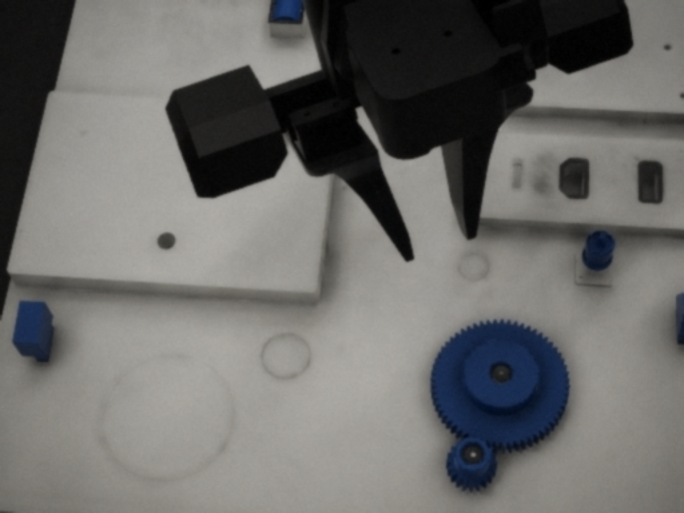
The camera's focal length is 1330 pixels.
**Question:** Looking at this photo, what's the depth of the small blue cylinder at (600,247)? Use a full sentence.
**Answer:** Relative to the camera, the small blue cylinder at (600,247) sits at a depth of 24.0 inches.

**Question:** Does pixel (673,84) lie farther from the camera than the small blue gear at (476,481)? Answer yes or no.
**Answer:** Yes.

**Question:** what is distance of the blue block at (32,315) to the camera
Use a full sentence.
**Answer:** In this image, the depth of the blue block at (32,315) is roughly 24.1 inches.

**Question:** how much further is pixel (206,62) than the large blue gear at (529,365) from the cam
Use a full sentence.
**Answer:** With the large blue gear at (529,365) set to zero depth, pixel (206,62) sits at 4.4 inches.

**Question:** What's the z-distance of pixel (583,74) from the camera? Use a full sentence.
**Answer:** From the viewpoint of this photo, pixel (583,74) is 26.6 inches away.

**Question:** Depth of pixel (195,250) from the viewer? Tell me briefly.
**Answer:** The range from the camera to pixel (195,250) is 25.1 inches.

**Question:** Give an estimate of the distance between the large blue gear at (529,365) and the small blue gear at (476,481). Reply in plain English.
**Answer:** Straight-line distance, the large blue gear at (529,365) to the small blue gear at (476,481): 2.2 inches.

**Question:** Guess how far pixel (553,183) is from the lens. Tell me briefly.
**Answer:** Pixel (553,183) has a depth from the camera of 25.5 inches.

